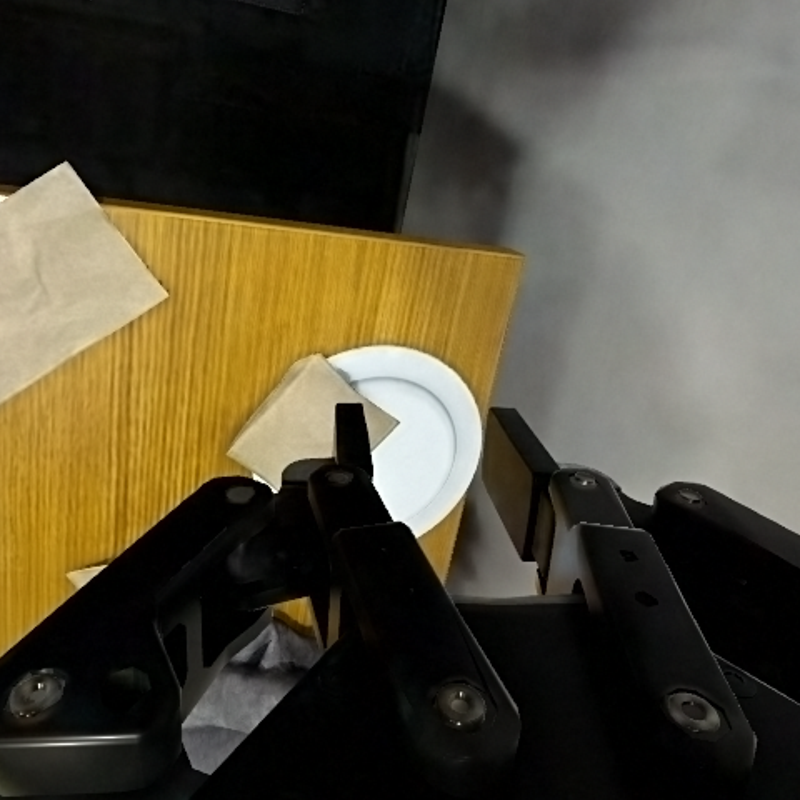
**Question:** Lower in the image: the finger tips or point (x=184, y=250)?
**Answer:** The finger tips.

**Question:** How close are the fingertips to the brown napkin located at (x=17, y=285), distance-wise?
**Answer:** Roughly 34 cm.

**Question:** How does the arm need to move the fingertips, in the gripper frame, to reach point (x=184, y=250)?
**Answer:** Left by 12 cm, up by 0 cm and forward by 28 cm.

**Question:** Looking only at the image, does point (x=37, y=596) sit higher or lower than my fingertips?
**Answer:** Lower.

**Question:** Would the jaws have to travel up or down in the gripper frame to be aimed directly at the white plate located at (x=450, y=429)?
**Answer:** Down.

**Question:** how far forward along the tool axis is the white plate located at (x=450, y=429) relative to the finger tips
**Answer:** Roughly 31 cm.

